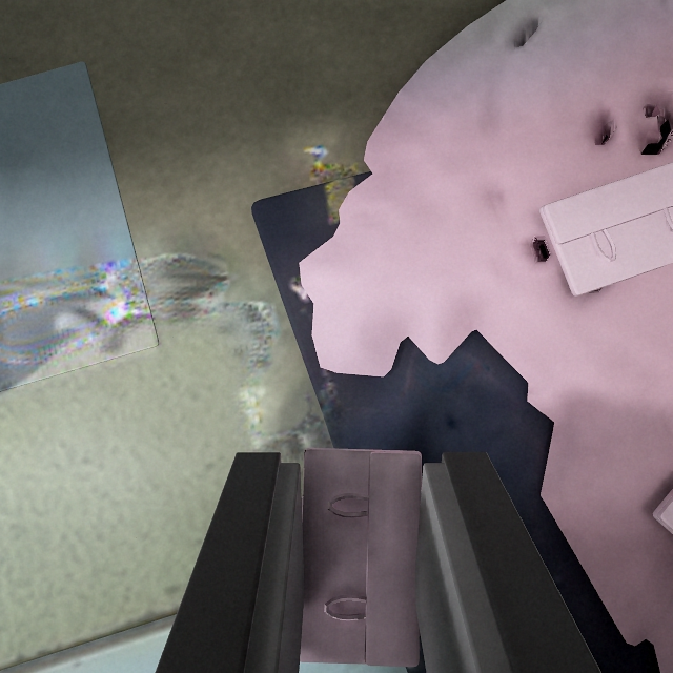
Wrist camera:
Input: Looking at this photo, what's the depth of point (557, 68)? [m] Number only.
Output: 0.117
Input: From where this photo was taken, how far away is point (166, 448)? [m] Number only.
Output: 0.120
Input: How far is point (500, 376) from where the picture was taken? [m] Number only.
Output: 0.119
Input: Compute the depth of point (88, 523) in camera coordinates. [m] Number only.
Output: 0.119
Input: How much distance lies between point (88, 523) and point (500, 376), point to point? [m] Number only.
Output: 0.100
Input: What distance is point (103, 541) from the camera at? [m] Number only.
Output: 0.118
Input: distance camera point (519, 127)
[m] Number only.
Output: 0.116
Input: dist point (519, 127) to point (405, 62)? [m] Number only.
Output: 0.036
